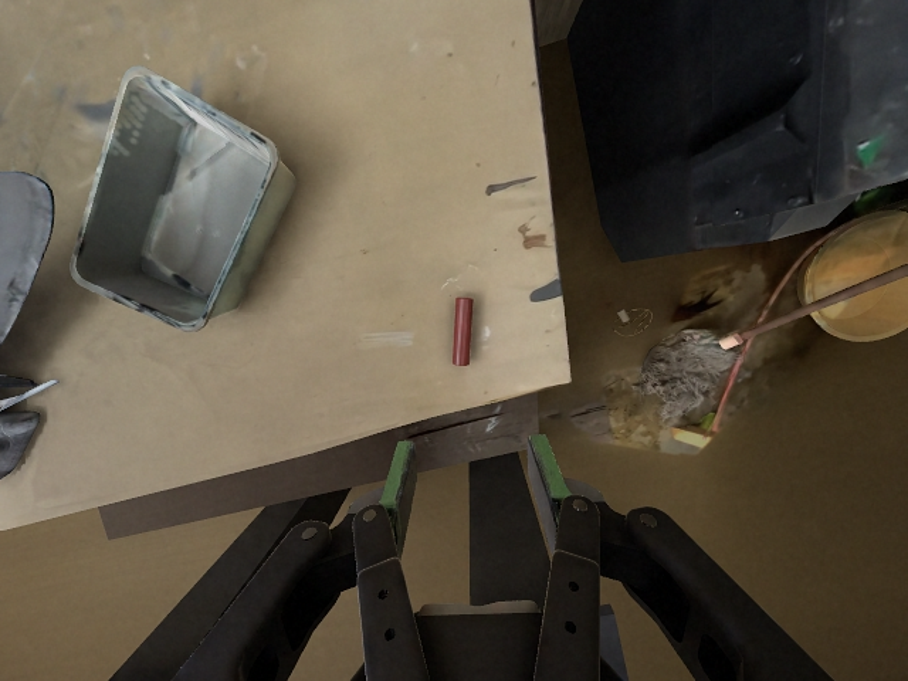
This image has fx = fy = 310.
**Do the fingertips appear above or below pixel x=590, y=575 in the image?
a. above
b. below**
a.

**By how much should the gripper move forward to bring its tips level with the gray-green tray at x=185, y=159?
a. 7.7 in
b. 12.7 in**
a.

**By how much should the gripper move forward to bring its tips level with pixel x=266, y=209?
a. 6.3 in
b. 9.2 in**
a.

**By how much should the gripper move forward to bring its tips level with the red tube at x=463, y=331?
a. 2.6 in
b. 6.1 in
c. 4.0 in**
b.

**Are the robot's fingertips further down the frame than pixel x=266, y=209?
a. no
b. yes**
b.

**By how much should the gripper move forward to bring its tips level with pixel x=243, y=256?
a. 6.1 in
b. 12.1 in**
a.

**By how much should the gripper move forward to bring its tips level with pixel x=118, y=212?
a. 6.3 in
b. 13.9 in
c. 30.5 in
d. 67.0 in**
a.

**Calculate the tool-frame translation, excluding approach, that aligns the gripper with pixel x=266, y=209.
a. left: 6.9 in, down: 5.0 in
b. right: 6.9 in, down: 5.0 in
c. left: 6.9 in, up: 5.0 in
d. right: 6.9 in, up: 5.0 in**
c.

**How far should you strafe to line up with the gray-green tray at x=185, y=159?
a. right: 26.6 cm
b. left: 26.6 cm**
b.

